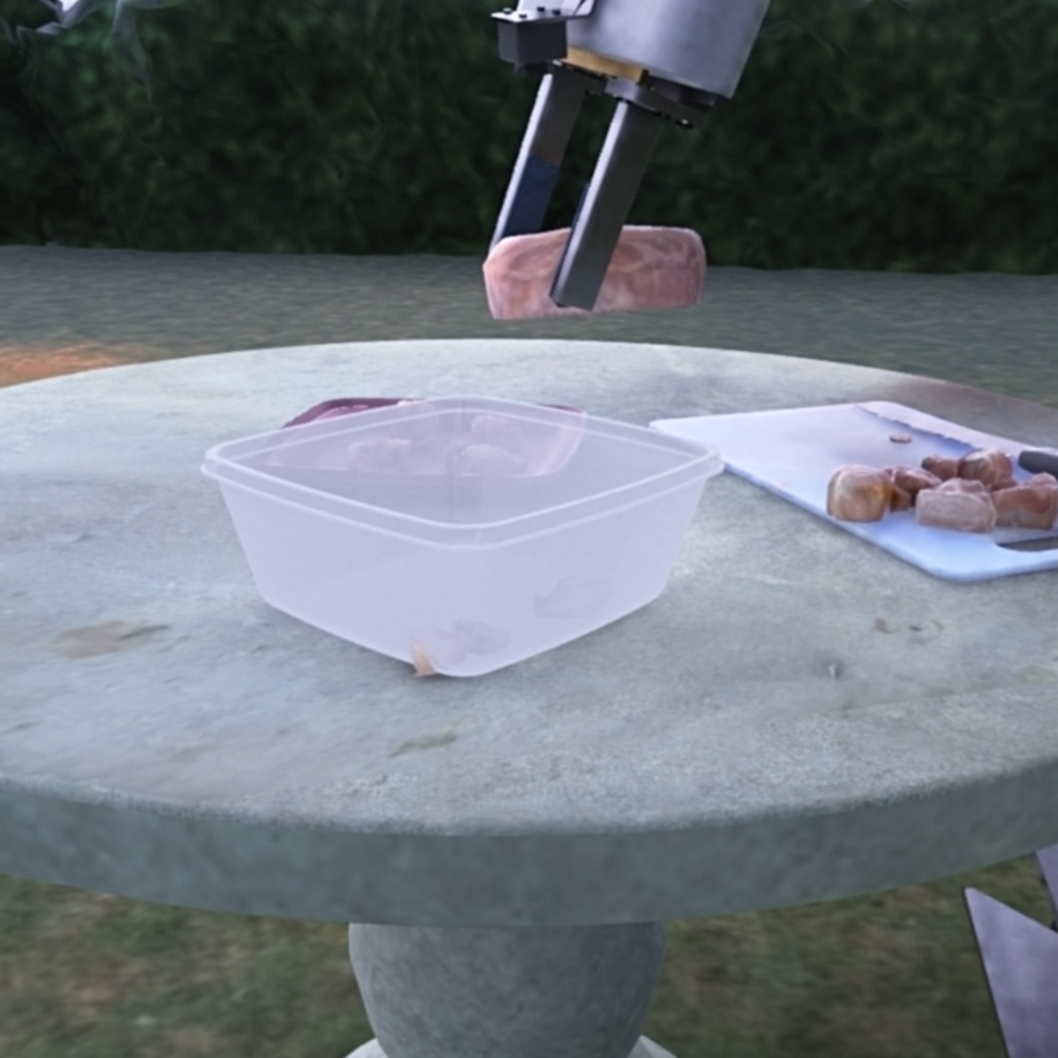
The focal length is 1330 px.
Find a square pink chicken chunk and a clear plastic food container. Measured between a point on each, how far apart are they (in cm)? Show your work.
Square pink chicken chunk: pixel (970, 514), depth: about 64.1 cm
Clear plastic food container: pixel (506, 490), depth: about 62.5 cm
Difference in the image plane: about 22.3 cm
Depth difference = 64.1 - 62.5 = 1.6 cm
Distance = sqrt(difference in the image plane^2 + depth difference^2) = sqrt(22.3^2 + 1.6^2) = 22.4 cm
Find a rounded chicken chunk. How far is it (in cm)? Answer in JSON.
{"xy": [872, 494], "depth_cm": 65.2}
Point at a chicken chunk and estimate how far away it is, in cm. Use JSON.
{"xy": [1036, 515], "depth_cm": 65.0}
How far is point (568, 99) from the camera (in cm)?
64.1
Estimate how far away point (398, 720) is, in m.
0.455
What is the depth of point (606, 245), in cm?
59.9
